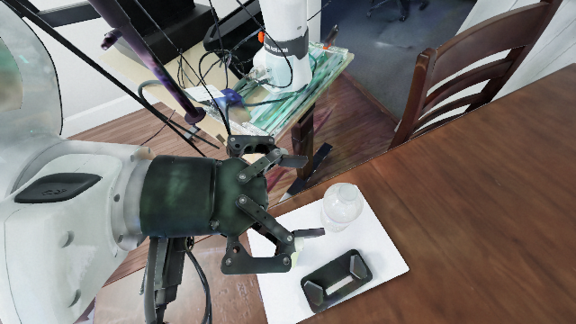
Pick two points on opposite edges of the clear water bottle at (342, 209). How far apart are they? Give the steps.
Actual span ≈ 5.8 cm
Edges: (325, 192), (353, 220)
Span in pixels = √((353 − 325)² + (220 − 192)²) = 40 px
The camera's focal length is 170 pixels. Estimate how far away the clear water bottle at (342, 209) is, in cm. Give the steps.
Distance = focal length × actual span ÷ span in pixels = 170 × 5.8 ÷ 40 = 24.6 cm
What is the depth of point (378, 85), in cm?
166.0
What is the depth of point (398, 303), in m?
0.326
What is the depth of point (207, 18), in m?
0.855
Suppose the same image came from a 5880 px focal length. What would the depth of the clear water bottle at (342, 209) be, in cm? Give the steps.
Distance = focal length × actual span ÷ span in pixels = 5880 × 5.8 ÷ 40 = 852.6 cm
